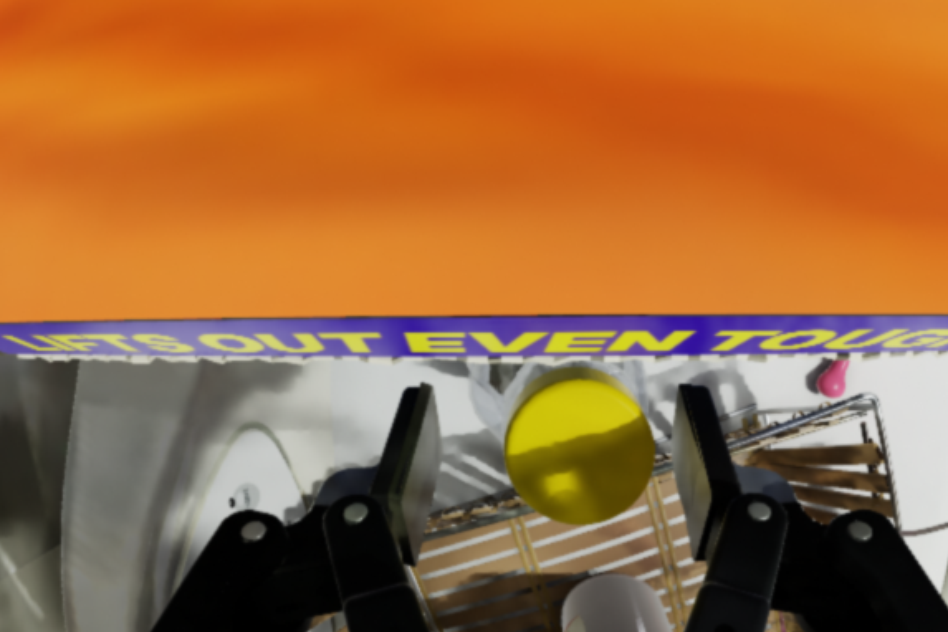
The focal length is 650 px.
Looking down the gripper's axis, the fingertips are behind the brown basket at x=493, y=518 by 84 mm.
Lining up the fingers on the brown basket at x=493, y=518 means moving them 29 mm left and 130 mm down.
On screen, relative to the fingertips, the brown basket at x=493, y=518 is lower.
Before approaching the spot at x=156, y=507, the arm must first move 194 mm left and 114 mm down.
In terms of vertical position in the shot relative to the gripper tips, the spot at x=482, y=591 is further down.
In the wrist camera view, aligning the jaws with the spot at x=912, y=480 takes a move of 244 mm right and 192 mm down.
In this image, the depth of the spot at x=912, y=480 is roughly 394 mm.
